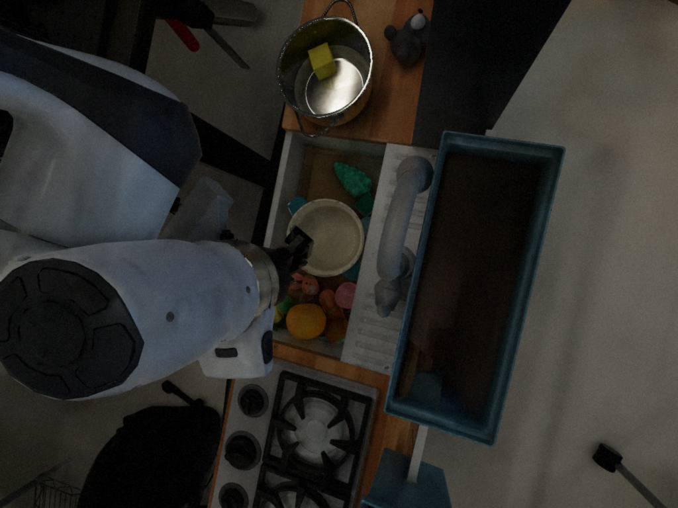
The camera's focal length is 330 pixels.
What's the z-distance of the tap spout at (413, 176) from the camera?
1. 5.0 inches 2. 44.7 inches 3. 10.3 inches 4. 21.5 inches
3
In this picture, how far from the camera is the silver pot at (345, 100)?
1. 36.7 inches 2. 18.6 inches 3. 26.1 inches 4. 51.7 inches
2
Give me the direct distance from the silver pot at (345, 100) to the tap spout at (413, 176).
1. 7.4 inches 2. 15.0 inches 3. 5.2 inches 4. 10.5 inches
4
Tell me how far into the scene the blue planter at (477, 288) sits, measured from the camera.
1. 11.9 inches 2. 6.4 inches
1
